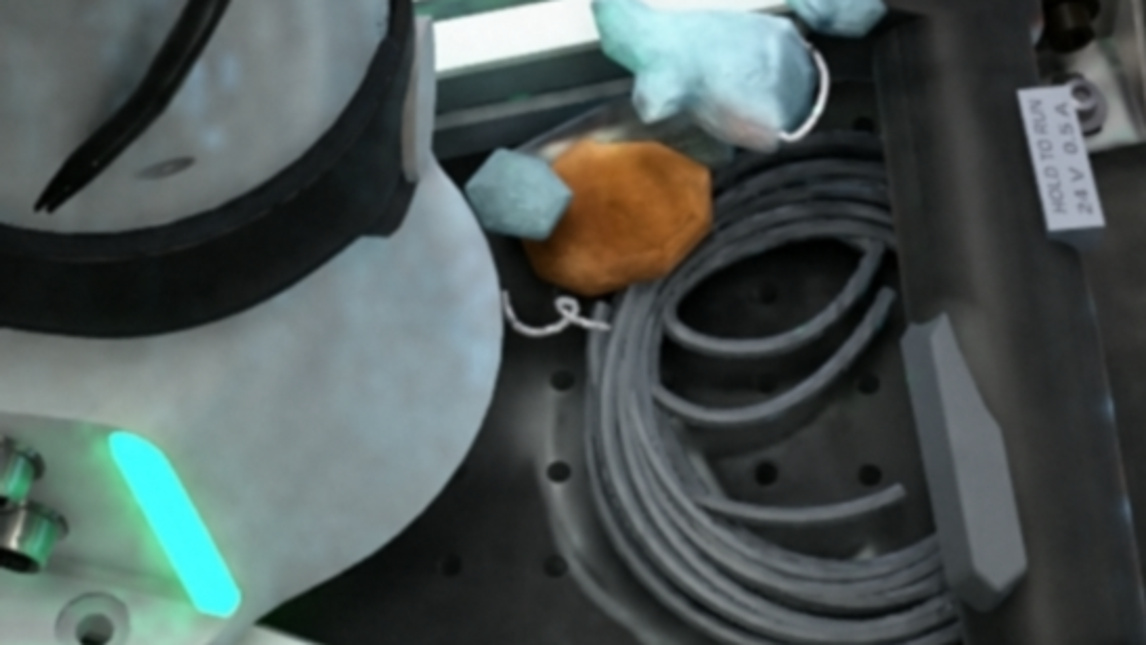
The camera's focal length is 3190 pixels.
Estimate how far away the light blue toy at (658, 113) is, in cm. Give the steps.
Real span ≈ 8.2 cm
Edge pixels: (532, 262), (745, 12)
Span in pixels = √((745 − 532)² + (262 − 12)²) = 328 px
Depth = focal length × real span / span in pixels = 3190 × 8.2 / 328 = 79.7 cm
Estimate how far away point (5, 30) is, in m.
0.538
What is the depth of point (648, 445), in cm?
76.3
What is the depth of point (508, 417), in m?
0.789
